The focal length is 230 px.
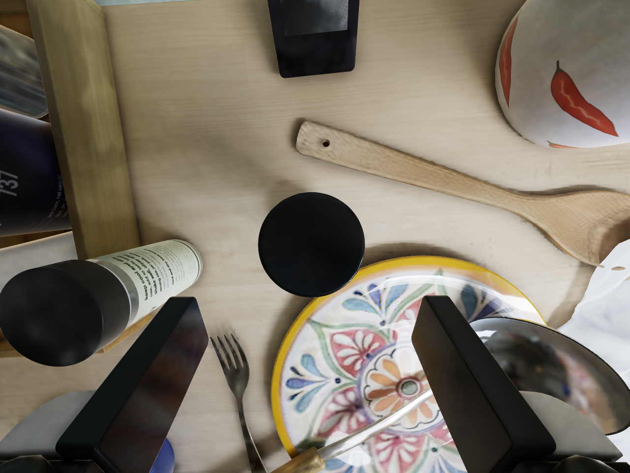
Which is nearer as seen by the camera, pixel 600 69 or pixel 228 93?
pixel 600 69

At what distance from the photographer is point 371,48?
0.630 feet

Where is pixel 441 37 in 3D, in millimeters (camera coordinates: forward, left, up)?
(191, -103, 162)

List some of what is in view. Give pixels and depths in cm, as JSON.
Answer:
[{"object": "wooden spoon", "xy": [588, 231], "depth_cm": 20.8}, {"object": "silver fork", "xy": [234, 382], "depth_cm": 23.2}]

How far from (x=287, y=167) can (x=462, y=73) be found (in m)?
0.166

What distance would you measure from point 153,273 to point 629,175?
1.298ft

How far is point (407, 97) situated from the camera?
0.648 feet

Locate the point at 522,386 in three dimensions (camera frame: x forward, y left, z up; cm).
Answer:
(20.5, -18.2, -13.1)

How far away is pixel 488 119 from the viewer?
0.200 m

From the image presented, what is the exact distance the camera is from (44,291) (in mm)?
109

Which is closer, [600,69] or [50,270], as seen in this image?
[50,270]

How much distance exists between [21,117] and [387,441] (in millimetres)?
402

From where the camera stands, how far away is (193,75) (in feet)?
0.638

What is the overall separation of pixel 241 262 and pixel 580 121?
27.1 cm

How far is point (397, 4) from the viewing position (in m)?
0.188

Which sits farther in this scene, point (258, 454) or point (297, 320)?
point (258, 454)

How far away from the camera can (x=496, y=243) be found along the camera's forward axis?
0.709 feet

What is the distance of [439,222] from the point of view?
0.213 metres
